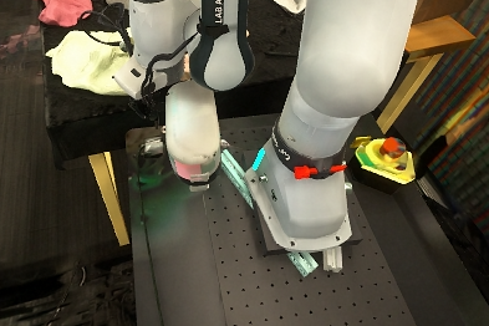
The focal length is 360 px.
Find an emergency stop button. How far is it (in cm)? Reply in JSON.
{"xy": [388, 166], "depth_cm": 70.7}
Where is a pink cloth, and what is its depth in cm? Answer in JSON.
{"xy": [60, 0], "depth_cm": 98.4}
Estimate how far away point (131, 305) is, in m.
1.365
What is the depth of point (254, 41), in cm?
99.8
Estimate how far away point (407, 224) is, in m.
0.719
